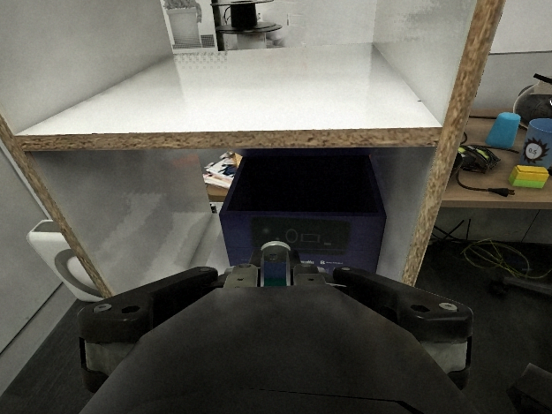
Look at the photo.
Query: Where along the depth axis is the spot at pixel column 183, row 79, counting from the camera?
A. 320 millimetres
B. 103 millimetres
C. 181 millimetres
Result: A
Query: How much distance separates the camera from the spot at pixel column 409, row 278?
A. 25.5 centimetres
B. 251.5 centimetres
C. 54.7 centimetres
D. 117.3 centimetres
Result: A
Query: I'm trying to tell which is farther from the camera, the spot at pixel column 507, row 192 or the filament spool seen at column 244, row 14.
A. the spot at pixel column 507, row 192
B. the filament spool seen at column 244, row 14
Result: B
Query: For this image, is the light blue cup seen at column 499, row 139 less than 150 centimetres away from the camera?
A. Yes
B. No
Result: A
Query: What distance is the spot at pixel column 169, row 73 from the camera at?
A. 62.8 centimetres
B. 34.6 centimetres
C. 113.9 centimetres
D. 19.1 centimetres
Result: B
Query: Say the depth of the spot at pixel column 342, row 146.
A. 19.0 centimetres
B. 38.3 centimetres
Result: A
